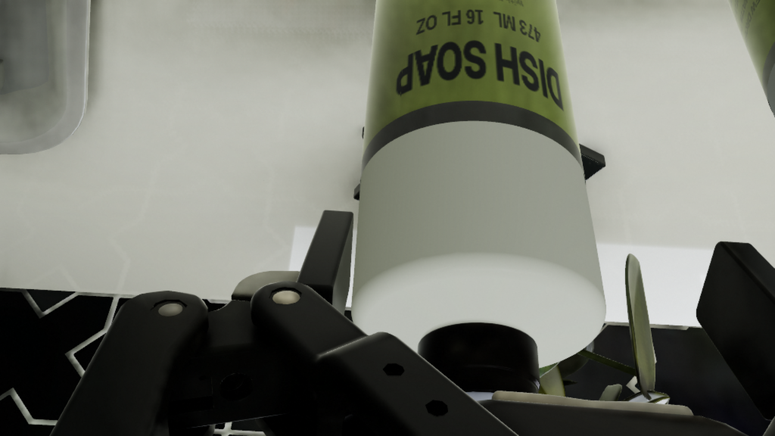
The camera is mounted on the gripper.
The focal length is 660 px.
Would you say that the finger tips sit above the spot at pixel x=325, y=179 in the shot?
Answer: no
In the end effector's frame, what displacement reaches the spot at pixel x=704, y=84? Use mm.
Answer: 111 right, then 0 up, then 175 forward
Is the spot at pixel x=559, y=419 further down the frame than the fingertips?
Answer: yes
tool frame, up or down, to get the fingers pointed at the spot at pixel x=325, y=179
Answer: down
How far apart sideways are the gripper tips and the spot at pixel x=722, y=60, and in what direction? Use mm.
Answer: 114 right
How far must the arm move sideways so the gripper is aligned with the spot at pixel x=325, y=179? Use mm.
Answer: 84 left
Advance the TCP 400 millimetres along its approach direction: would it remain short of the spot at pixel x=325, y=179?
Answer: no
